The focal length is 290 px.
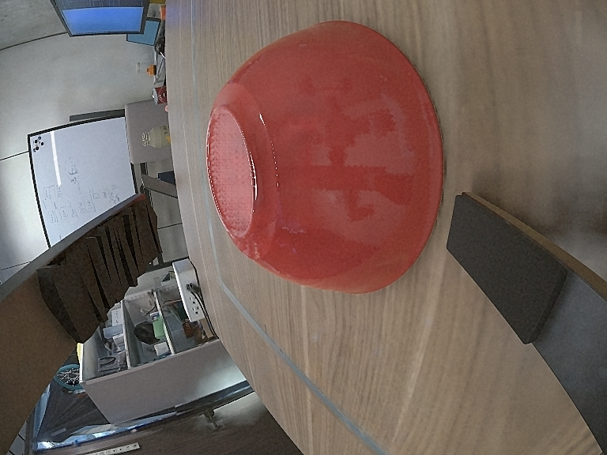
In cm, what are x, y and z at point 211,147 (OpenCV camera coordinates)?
(-5.1, -4.4, 14.9)

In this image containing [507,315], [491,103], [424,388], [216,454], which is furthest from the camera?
[216,454]

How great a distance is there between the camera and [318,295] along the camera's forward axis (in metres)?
0.201

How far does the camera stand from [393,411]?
0.511 feet

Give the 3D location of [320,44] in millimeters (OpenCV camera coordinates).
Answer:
(7, -74, 101)

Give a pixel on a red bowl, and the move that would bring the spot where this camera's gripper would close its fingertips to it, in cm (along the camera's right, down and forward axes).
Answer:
(277,159), offset (-0.9, -2.2, 1.4)

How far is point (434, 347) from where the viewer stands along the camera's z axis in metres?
0.122

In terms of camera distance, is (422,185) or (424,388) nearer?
(422,185)

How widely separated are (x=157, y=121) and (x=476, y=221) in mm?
1866

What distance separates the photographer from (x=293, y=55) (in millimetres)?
101

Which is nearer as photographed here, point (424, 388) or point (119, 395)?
point (424, 388)

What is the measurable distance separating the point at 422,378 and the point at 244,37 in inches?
10.89

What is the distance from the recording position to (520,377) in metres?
0.083

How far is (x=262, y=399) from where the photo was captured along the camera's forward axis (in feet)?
1.449

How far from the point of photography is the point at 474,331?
101mm

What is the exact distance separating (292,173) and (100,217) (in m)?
0.064

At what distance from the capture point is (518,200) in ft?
0.256

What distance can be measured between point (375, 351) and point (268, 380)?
272mm
